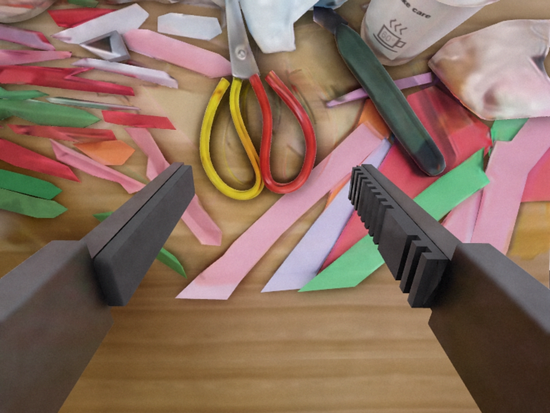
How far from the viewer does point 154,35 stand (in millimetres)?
249

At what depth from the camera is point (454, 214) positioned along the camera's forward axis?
25.3cm

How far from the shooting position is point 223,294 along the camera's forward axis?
0.253m

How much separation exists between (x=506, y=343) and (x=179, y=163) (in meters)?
0.093

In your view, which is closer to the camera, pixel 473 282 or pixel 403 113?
pixel 473 282

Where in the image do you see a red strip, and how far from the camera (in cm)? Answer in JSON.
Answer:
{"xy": [75, 137], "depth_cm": 25.1}

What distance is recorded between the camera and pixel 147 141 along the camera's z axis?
251mm

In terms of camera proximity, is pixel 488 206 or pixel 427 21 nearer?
pixel 427 21

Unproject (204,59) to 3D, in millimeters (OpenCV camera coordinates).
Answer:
(-64, -133, 249)

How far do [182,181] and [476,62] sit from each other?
0.281m

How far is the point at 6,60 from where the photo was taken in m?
0.249

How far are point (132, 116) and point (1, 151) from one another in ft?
0.403

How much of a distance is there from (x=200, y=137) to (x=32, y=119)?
156 millimetres

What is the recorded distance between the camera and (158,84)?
251mm

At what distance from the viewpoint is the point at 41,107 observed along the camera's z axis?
25.0 centimetres

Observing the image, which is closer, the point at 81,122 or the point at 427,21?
the point at 427,21

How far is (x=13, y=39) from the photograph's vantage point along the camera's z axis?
0.247 metres

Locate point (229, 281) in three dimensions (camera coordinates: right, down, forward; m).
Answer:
(-0.042, 0.068, 0.252)
